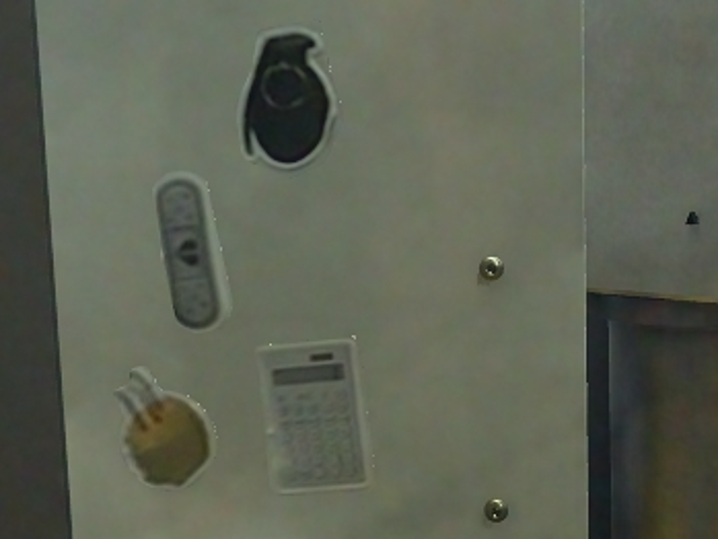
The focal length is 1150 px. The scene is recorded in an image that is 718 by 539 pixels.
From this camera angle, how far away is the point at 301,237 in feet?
1.468

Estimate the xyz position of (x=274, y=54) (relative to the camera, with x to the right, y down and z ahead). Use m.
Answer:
(-0.032, -0.082, 0.442)

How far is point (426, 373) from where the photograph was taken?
0.445 m

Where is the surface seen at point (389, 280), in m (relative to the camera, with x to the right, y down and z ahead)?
(0.012, 0.004, 0.444)

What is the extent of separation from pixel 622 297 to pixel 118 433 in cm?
31.0

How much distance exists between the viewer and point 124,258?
458 millimetres

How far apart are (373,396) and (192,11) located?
0.165 m

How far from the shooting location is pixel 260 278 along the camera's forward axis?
17.76 inches

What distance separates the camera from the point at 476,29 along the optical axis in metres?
0.431

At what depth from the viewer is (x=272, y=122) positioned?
445 mm

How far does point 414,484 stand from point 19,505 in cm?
27.7

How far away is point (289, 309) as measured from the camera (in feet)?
1.479

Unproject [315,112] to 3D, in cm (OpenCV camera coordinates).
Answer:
(-1.7, -6.0, 44.2)

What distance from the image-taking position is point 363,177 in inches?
17.41

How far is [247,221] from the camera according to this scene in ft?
1.476
